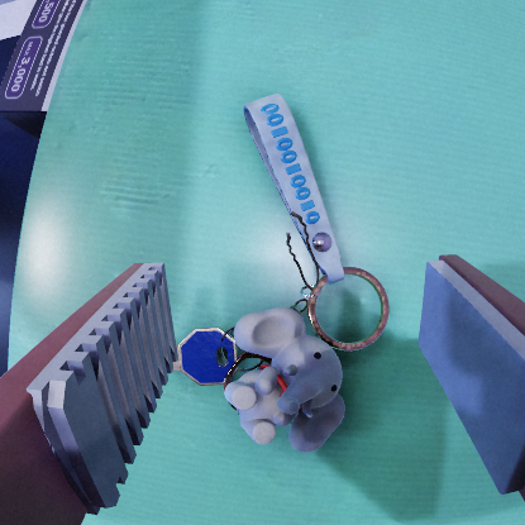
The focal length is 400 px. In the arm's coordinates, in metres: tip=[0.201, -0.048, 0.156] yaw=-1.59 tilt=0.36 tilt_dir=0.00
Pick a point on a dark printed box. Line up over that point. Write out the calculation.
Dark printed box: at (52, 9)
Where the gripper would land: (295, 292)
Error right in the image ≈ -0.126 m
Error up in the image ≈ 0.149 m
Image right, in the arm's axes = (cos(yaw), sin(yaw)) = (cos(-1.59), sin(-1.59)) = (-0.019, -1.000)
Image up, in the arm's axes = (-sin(yaw), cos(yaw)) = (1.000, -0.019)
Move = error right · image right + error up · image up = -0.126 · (-0.019, -1.000) + 0.149 · (1.000, -0.019) = (0.151, 0.123) m
Target = tip + move = (0.201, -0.048) + (0.151, 0.123) = (0.352, 0.075) m
Length of the move = √(0.151² + 0.123²) = 0.195 m
Lined up before moving (within 0.02 m)? 0.195 ≥ 0.02, so no
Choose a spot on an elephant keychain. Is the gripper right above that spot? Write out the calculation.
Elephant keychain: at (308, 377)
Where the gripper would land: (295, 292)
Error right in the image ≈ 0.004 m
Error up in the image ≈ -0.027 m
Image right, in the arm's axes = (cos(yaw), sin(yaw)) = (cos(-1.59), sin(-1.59)) = (-0.019, -1.000)
Image up, in the arm's axes = (-sin(yaw), cos(yaw)) = (1.000, -0.019)
Move = error right · image right + error up · image up = 0.004 · (-0.019, -1.000) + (-0.027) · (1.000, -0.019) = (-0.027, -0.003) m
Target = tip + move = (0.201, -0.048) + (-0.027, -0.003) = (0.174, -0.051) m
Length of the move = √((-0.027)² + (-0.003)²) = 0.027 m
Lined up (within 0.02 m)? 0.027 ≥ 0.02, so no
